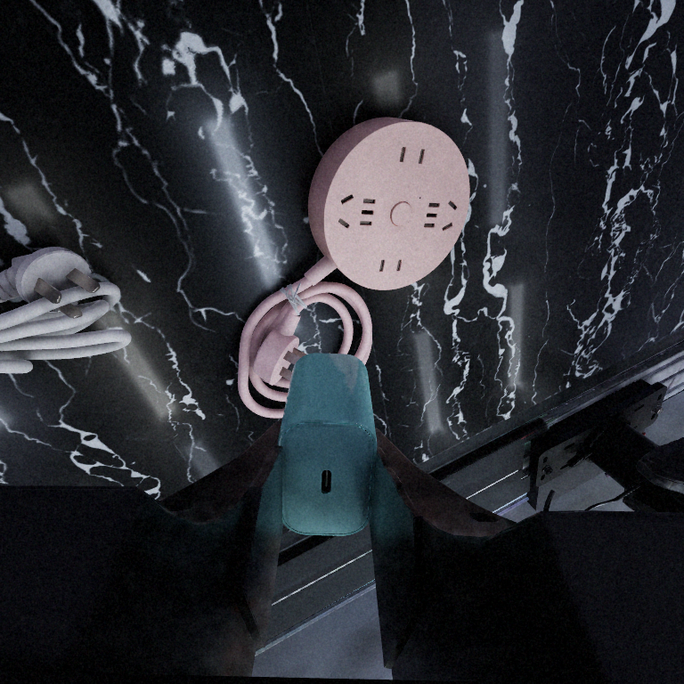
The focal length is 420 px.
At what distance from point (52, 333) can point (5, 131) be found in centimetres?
9.8

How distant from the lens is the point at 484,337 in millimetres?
389

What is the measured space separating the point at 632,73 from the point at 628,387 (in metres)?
0.381

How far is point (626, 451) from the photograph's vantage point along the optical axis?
0.477 m

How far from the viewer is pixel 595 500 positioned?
68.4 centimetres

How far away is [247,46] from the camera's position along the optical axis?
0.693 ft

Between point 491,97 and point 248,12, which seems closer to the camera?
point 248,12

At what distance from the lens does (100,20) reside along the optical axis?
7.32 inches

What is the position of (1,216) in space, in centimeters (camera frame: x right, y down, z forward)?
(-16.7, -6.1, 20.7)

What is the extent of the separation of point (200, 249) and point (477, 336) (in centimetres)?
25.2

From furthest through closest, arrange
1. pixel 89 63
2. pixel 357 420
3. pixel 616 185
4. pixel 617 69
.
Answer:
pixel 616 185 → pixel 617 69 → pixel 89 63 → pixel 357 420

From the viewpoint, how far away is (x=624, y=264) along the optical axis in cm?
41.6

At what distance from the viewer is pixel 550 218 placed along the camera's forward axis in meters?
0.348

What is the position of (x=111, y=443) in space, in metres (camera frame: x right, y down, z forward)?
(-0.159, 0.071, 0.293)

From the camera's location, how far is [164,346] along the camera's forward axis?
272 millimetres

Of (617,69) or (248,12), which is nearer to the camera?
(248,12)

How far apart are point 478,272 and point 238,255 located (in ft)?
0.643
